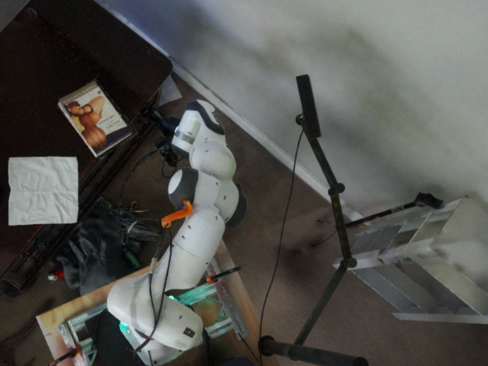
Question: the book at column 86, row 103, width
I need it in meters.
Answer: That'd be about 0.14 m.

Question: the book at column 86, row 103 vs the wooden clothes hanger at column 3, row 348, which is further away
Answer: The wooden clothes hanger is more distant.

Question: Tell me the width of the white square sheet at column 49, row 193 in the real world. I need it in meters.
Answer: About 0.20 m.

Question: How long is it, the book at column 86, row 103 in meters?
Answer: It's about 0.20 m long.

